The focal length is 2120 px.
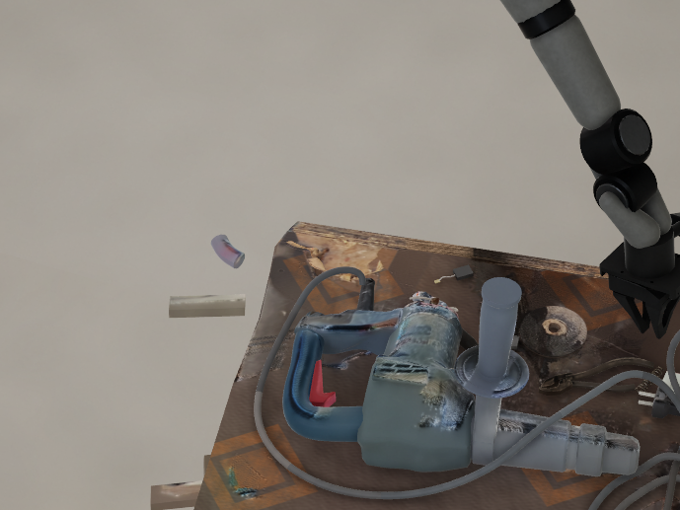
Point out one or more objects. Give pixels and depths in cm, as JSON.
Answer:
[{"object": "grey power cord", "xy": [677, 404], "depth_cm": 247.4}, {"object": "pliers", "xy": [565, 386], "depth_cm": 256.2}, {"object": "rotary hammer drill", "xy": [413, 416], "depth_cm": 244.8}, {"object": "abrasive disc", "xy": [560, 344], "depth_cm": 261.7}]

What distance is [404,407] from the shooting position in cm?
245.3

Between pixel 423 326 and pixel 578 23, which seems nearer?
pixel 578 23

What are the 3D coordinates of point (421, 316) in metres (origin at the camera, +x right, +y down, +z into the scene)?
(0.098, 0.073, 2.542)

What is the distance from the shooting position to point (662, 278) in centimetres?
243.1

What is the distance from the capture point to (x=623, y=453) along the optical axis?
2439mm

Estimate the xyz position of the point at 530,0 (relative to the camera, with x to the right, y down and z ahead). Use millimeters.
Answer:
(209, -279, 2327)

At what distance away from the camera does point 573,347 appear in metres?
2.613

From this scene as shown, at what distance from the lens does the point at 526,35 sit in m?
2.355

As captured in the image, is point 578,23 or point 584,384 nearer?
point 578,23

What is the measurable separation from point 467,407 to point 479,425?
29 millimetres

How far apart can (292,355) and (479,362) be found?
0.255m

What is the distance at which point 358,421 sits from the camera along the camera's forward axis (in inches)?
96.65

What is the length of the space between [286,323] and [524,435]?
0.334 m

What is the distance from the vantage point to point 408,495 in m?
2.456

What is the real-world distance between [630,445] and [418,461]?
0.244 metres

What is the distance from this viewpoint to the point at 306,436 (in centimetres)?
247.2
